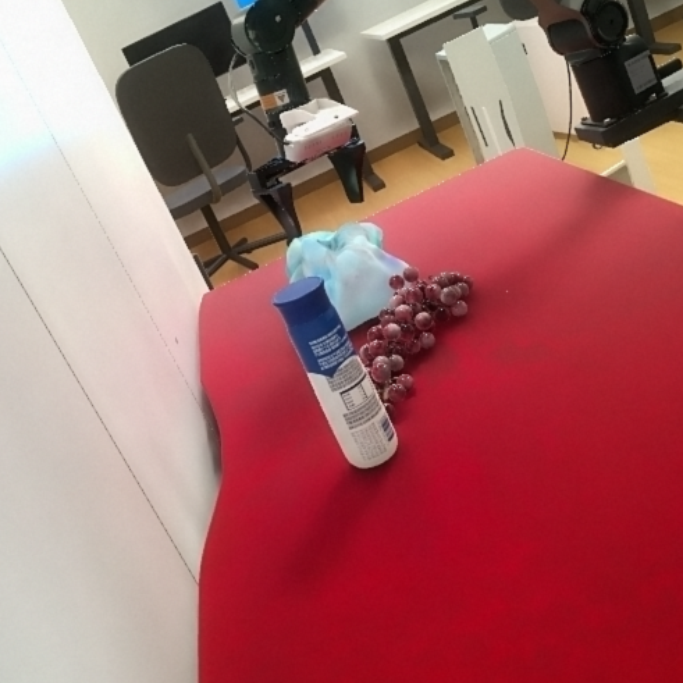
Distance from the point at column 219, row 451 to the point at column 178, row 246, in cm? Reply in plain English.
Answer: My estimate is 60.4 centimetres.
Is the point at column 178, row 246 less than 250 centimetres from the camera? True or false?
Answer: True.
distance camera the point at column 508, row 529
Measure in cm. Reply in plain English.
Answer: The depth is 64.6 centimetres.
Work out which of the point at column 349, row 513 and the point at column 85, row 141 is closer to the camera. Reply in plain English.
Answer: That's the point at column 349, row 513.
What's the camera's distance to the point at column 545, row 276, in cm? Reply in plain English.
Answer: The camera is 100.7 centimetres from the point at column 545, row 276.
Where along the depth axis is the point at column 219, row 451, counting from the camera, in cm? Reply in plain English.
Answer: 113.5 centimetres from the camera.
the camera and the point at column 290, row 672 less than 100 centimetres apart? True or false?
Answer: True.
Length of the straight line joining the point at column 508, row 529 and the point at column 85, row 141, in cm? Reply in plain English.
Answer: About 82.3 centimetres, straight-line.
